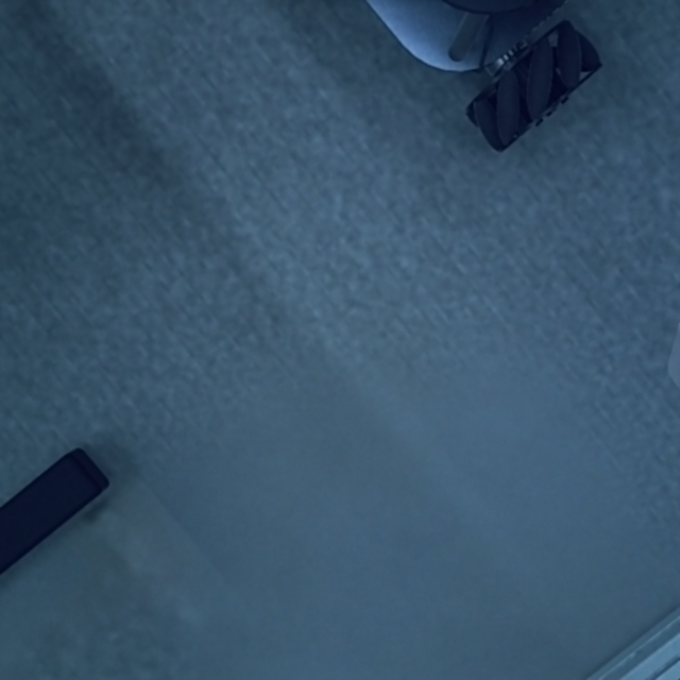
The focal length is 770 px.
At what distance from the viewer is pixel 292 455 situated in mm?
969

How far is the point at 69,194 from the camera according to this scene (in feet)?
3.105

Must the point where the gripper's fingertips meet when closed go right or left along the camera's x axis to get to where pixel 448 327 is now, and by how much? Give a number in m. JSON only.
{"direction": "right", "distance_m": 0.137}

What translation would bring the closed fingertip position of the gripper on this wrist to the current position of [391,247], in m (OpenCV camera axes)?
(0.065, -0.111, 0.877)

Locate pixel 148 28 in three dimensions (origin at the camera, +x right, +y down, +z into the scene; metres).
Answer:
(-0.234, -0.380, 0.934)

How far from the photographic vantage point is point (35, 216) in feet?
3.110

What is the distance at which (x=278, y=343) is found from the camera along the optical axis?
960mm

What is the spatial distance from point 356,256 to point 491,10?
37.3 cm

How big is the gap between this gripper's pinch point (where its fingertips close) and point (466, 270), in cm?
89.7

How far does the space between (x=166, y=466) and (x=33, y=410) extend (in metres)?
0.181

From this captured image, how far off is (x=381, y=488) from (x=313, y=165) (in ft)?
1.358

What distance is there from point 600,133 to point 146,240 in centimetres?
57.8

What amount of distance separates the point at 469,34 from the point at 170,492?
2.093ft

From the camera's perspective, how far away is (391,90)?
0.941 meters

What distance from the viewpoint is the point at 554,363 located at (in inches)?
37.94

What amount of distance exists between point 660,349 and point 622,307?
7.2cm

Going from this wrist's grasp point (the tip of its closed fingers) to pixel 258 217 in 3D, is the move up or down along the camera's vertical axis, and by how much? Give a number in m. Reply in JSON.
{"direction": "up", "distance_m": 0.147}

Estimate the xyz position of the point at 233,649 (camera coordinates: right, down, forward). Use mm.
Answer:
(-137, 398, 985)

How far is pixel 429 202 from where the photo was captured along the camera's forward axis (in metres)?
0.950

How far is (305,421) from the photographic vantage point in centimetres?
96.6

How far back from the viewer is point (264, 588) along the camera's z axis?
3.215ft

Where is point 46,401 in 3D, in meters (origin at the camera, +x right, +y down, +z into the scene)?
(-0.369, 0.077, 0.963)
